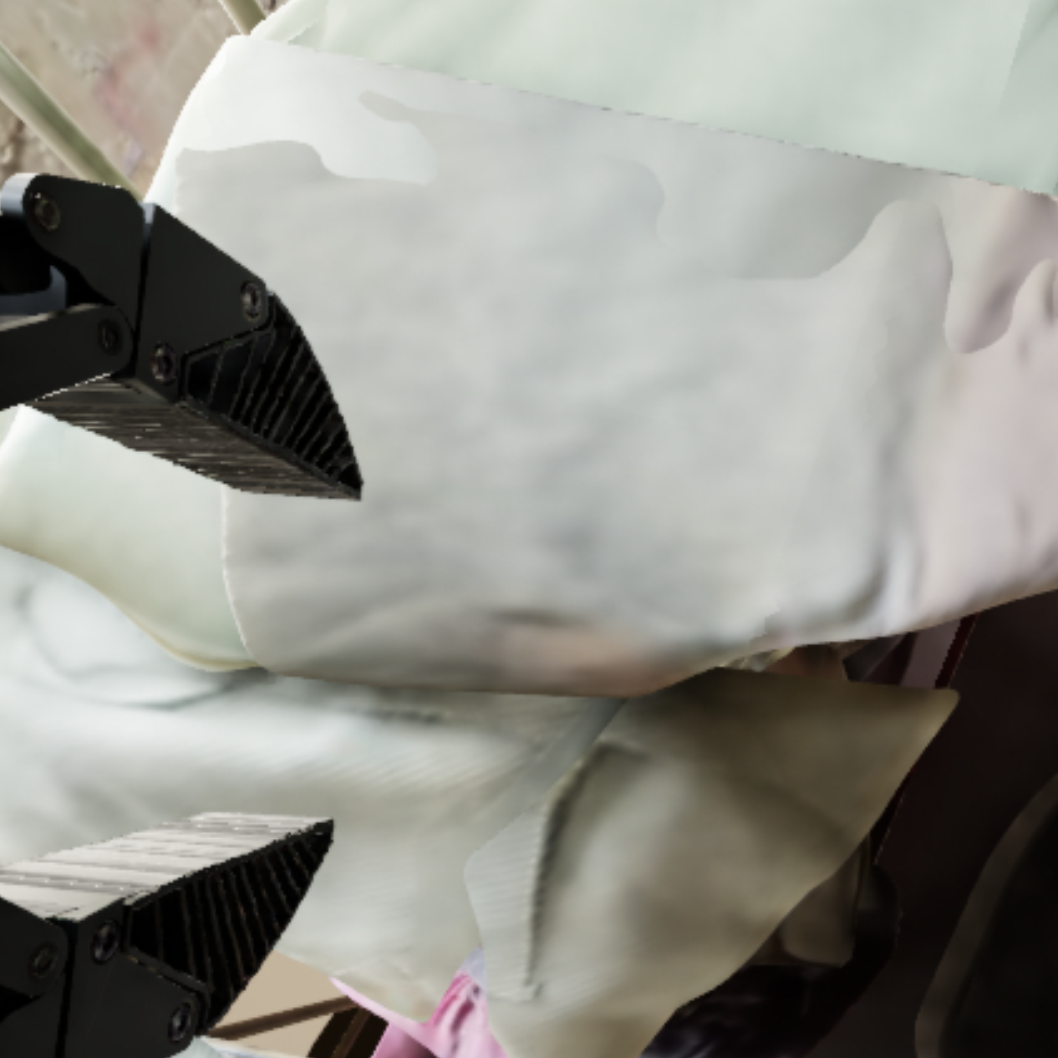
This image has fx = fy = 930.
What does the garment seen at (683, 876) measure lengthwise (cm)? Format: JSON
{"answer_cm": 14.2}
